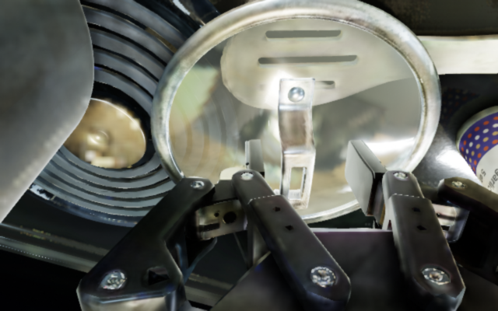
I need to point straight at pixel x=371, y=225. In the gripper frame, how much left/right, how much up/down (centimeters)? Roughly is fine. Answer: 8 to the right / 11 down
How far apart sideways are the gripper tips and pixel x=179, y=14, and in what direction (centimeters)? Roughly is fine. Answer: 7 to the left
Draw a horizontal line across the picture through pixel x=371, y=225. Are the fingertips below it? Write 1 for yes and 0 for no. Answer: 0
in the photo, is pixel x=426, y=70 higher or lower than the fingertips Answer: higher
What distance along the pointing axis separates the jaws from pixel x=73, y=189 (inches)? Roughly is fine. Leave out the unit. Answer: 3
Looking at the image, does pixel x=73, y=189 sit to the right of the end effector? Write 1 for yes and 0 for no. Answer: 0
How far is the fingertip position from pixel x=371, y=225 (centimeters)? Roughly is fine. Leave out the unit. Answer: 16
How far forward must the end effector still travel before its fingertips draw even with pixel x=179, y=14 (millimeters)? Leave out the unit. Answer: 45
